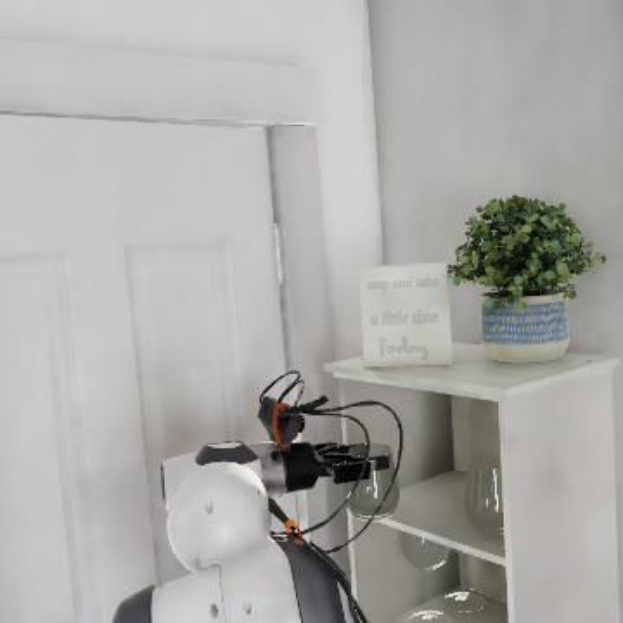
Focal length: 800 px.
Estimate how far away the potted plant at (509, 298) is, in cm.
131.7
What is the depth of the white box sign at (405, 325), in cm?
134.9
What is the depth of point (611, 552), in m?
1.356
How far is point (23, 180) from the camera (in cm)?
119.5
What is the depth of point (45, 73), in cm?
124.0
